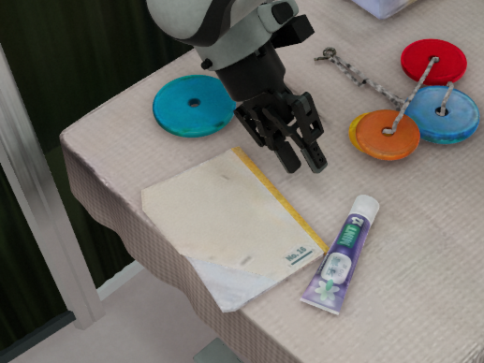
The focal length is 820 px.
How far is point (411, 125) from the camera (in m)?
1.116
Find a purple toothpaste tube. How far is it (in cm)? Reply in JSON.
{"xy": [344, 254], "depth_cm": 98.1}
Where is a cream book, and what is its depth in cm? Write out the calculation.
Location: (224, 193)
Edges: (187, 258), (276, 188)
Apparent size = √((276 − 187)² + (258 − 188)²) = 113 px
Real size ≈ 15.1 cm
Distance = focal length × real size / apparent size = 820 × 15.1 / 113 = 109.6 cm
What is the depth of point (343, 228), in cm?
100.5
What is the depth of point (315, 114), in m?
0.955
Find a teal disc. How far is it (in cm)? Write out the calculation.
Location: (180, 123)
Edges: (152, 106), (235, 106)
Apparent size = 235 − 152 = 83 px
Real size ≈ 11.7 cm
Distance = focal length × real size / apparent size = 820 × 11.7 / 83 = 115.6 cm
